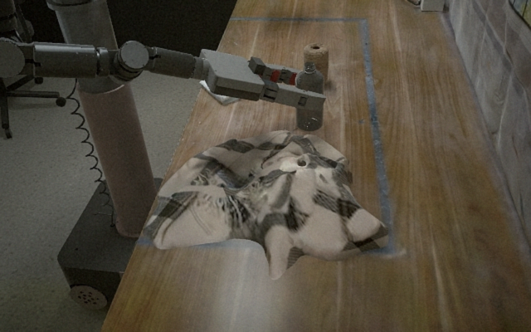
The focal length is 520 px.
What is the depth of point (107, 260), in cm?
178.8
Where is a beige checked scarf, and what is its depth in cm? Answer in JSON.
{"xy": [250, 189], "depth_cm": 106.1}
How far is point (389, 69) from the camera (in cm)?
147.6
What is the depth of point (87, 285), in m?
1.844
